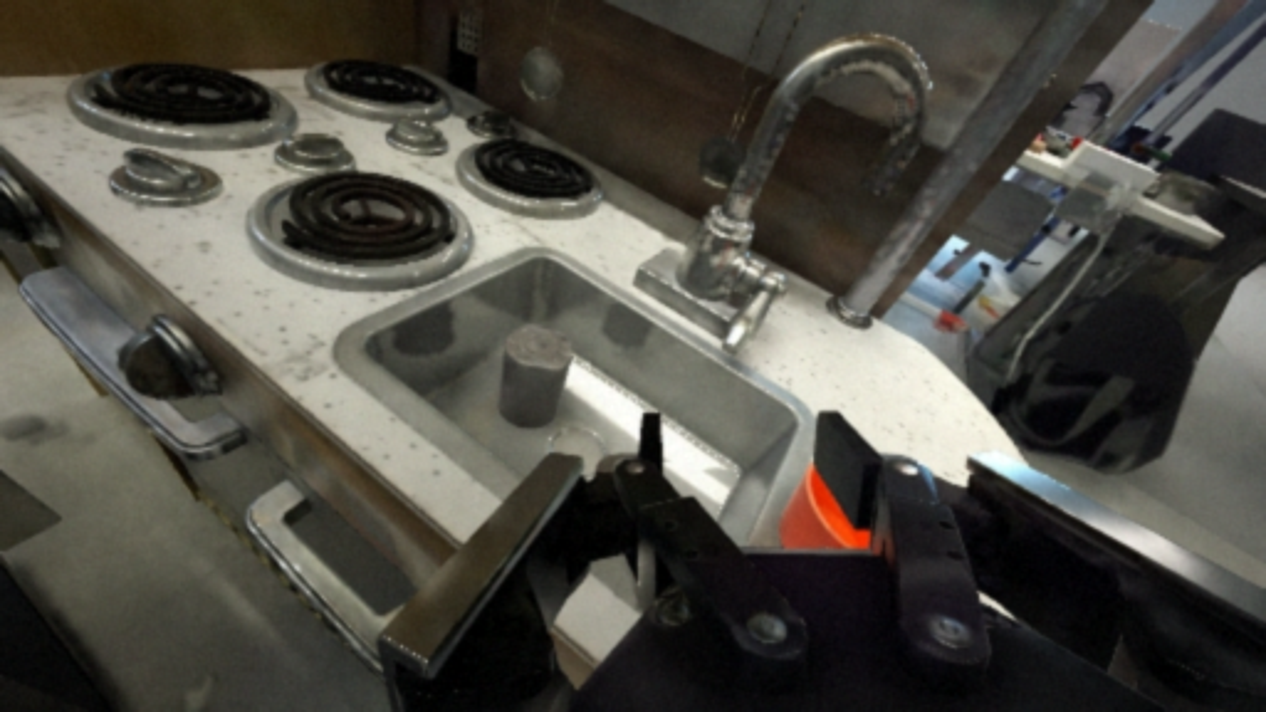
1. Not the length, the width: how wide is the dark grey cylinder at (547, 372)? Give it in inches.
Approximately 1.6 in.
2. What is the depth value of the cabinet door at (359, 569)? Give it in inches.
Approximately 13.3 in.
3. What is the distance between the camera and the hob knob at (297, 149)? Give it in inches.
Approximately 13.9 in.
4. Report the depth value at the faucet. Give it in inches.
Approximately 10.1 in.
